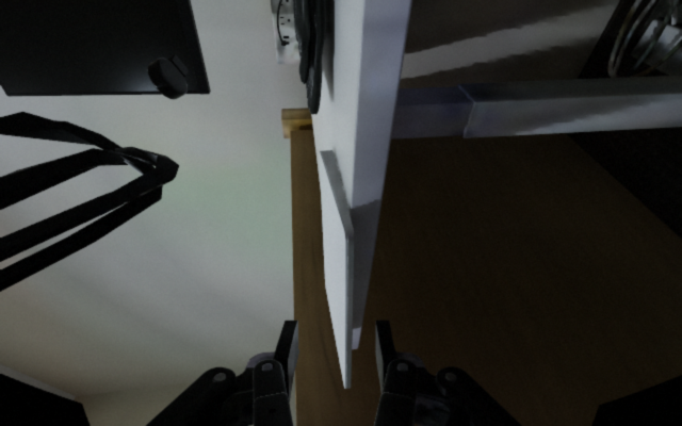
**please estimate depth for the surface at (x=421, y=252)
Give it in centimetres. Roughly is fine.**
57 centimetres

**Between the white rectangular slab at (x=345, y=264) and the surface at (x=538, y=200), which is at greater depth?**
The surface at (x=538, y=200)

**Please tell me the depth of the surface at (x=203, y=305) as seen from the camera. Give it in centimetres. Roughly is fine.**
165 centimetres

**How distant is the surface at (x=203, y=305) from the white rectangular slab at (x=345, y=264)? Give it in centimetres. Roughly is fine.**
169 centimetres

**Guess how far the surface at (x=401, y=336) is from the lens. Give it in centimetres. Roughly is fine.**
46 centimetres

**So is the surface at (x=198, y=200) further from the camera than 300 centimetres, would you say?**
No

